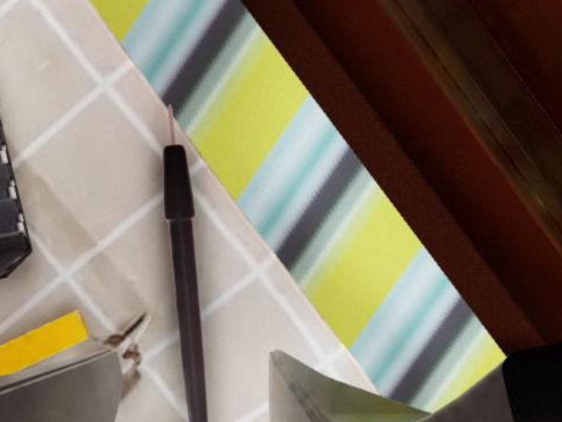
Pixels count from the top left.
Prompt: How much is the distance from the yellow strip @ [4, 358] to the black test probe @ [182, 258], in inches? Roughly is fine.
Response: 3 in

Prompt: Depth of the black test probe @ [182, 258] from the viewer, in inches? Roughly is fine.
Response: 6 in

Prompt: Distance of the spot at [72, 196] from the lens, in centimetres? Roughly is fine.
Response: 16 cm

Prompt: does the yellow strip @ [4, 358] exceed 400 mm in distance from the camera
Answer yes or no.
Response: No

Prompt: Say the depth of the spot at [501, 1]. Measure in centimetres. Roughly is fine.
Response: 28 cm

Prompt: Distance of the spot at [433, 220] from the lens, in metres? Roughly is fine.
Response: 0.55 m

